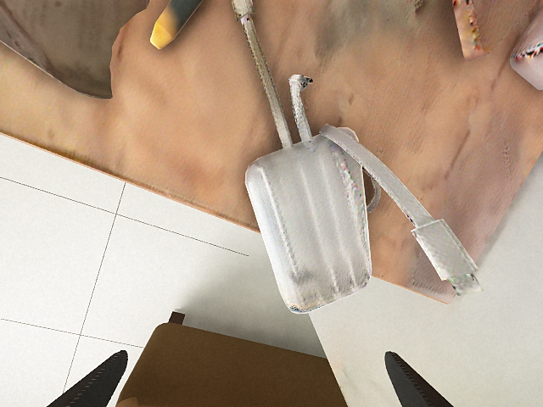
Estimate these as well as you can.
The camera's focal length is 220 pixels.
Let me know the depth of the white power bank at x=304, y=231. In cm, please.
12.3 cm.
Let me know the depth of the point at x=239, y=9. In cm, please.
10.8 cm.
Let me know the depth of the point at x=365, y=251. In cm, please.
13.2 cm.
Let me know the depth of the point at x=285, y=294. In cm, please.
13.3 cm.
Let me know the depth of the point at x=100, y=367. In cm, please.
6.7 cm.
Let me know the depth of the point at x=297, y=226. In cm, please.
12.1 cm.
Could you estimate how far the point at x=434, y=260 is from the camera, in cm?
6.6 cm.
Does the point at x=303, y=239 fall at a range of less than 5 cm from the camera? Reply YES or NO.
NO.
